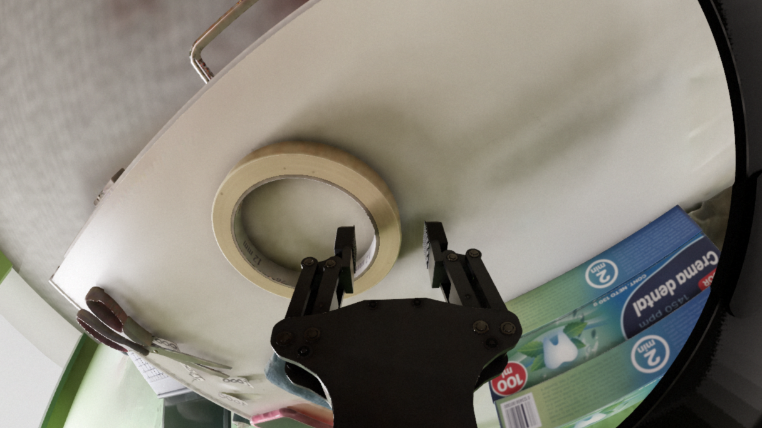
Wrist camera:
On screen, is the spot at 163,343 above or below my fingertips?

below

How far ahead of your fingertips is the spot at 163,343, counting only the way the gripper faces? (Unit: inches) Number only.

0.4

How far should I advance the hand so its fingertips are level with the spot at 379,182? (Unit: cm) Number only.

0.7

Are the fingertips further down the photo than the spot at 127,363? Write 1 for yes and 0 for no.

0

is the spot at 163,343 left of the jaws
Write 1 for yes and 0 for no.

1

